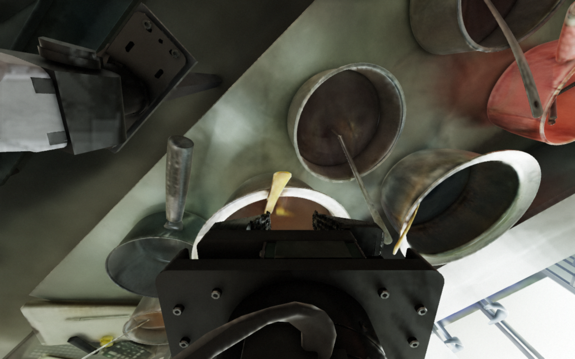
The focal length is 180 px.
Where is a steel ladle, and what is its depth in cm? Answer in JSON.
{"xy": [529, 85], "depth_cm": 25.0}
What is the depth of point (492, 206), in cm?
38.9
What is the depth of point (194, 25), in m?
0.842
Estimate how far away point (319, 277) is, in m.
0.063
